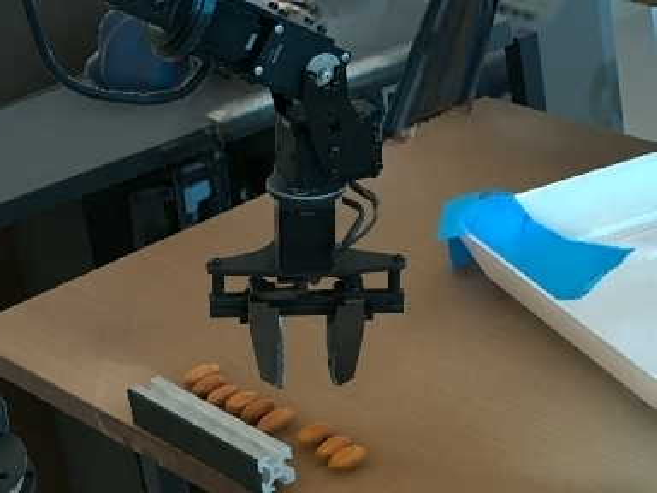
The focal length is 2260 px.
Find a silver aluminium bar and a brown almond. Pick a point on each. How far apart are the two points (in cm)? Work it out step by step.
Silver aluminium bar: at (168, 406), depth ≈ 119.7 cm
Brown almond: at (257, 409), depth ≈ 120.4 cm
Difference across the image ≈ 4.7 cm
Depth difference = 120.4 - 119.7 = 0.7 cm
Total distance = √(difference across the image² + depth difference²) = √(4.7² + 0.7²) = 4.8 cm
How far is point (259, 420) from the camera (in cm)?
120.9
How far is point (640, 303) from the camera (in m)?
1.250
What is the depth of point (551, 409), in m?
1.164
